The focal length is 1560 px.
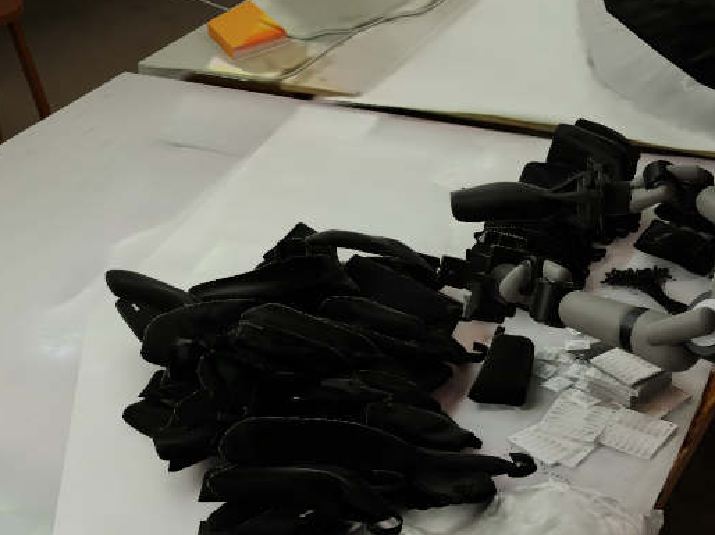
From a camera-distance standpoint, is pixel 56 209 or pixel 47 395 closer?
pixel 47 395

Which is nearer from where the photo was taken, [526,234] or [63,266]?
[526,234]

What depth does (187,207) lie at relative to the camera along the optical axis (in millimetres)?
3094

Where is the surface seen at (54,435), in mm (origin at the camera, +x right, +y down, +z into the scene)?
(-464, 258, 2403)

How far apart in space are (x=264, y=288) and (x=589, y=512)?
28.17 inches

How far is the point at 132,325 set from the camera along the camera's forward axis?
96.28 inches

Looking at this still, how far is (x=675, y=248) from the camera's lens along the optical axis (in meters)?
2.746

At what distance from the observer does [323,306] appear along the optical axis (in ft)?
8.066

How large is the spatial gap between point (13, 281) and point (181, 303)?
1.727 feet

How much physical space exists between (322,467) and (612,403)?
0.520 m

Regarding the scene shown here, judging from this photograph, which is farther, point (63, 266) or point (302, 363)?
point (63, 266)

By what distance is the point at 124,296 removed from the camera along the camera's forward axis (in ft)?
8.265

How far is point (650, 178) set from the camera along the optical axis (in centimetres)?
259.4

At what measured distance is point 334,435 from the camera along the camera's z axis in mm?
2174

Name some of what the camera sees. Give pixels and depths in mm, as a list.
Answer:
- black pouch (416, 428): 2217 mm

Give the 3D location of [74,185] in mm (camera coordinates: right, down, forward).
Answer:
(-580, -168, 3212)

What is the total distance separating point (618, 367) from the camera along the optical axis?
7.840 feet

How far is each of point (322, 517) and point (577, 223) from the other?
821 millimetres
